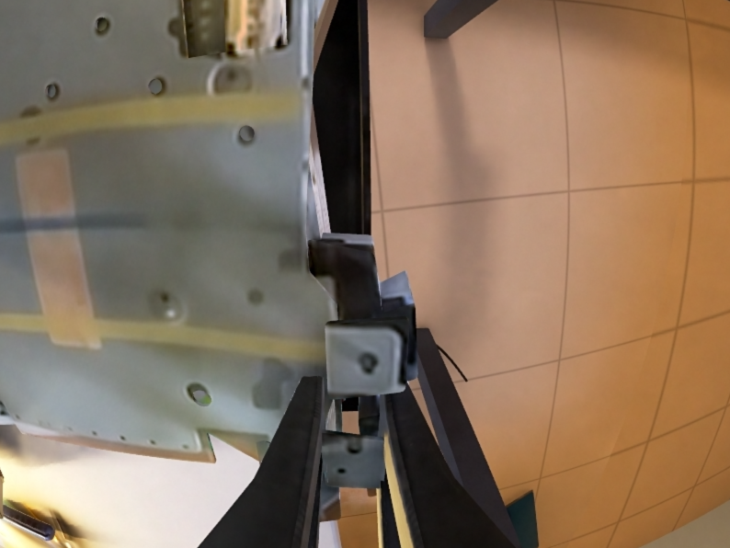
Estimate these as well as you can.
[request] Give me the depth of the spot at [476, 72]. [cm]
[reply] roughly 78.2cm
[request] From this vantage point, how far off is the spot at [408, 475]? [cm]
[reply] roughly 6.6cm
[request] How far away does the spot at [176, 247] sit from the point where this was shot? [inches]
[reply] roughly 3.6in
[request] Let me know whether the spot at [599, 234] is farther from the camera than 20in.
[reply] yes
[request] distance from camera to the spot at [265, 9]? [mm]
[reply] roughly 74mm
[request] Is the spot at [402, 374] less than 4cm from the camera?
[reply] no
